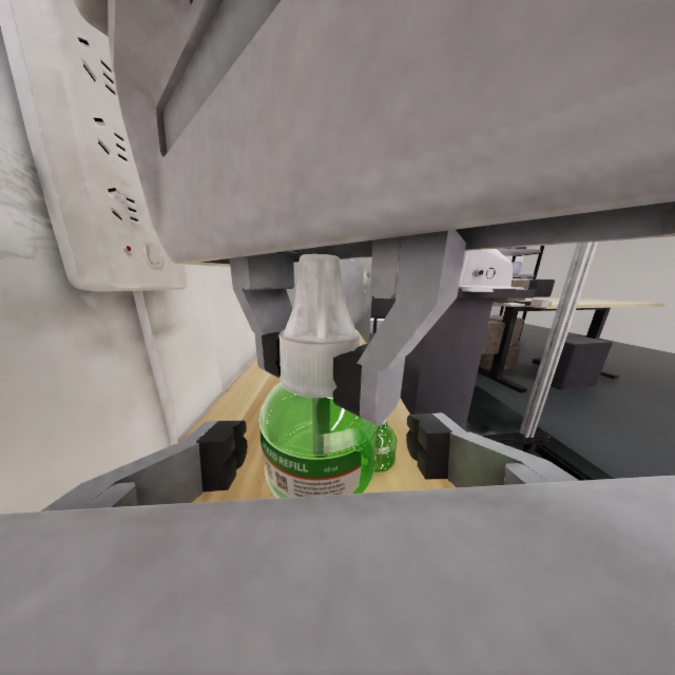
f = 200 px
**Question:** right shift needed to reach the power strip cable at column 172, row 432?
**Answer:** No

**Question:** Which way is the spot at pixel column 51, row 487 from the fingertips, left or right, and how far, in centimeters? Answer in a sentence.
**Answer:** For the fingers to line up with the spot at pixel column 51, row 487, the hand should shift 18.4 cm left.

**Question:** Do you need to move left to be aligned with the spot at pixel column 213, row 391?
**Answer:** Yes

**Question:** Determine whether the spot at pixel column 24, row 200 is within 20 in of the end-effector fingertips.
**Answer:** Yes

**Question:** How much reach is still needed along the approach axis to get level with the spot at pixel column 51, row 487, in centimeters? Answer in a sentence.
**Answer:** For the fingertips to be even with the spot at pixel column 51, row 487, the arm must advance 5.0 cm.

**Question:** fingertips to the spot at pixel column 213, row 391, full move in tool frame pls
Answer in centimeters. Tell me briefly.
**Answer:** Shift 18.4 cm left, 7.2 cm down and 24.4 cm forward.

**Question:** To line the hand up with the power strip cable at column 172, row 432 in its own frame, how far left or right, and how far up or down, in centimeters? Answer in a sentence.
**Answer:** It's 17.6 cm left and 8.2 cm down in the gripper's frame.

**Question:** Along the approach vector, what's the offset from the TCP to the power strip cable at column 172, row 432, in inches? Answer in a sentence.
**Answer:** Ignoring sideways offset, the power strip cable at column 172, row 432 is ahead of the fingertips along the gripper's pointing direction by 5.6 in.

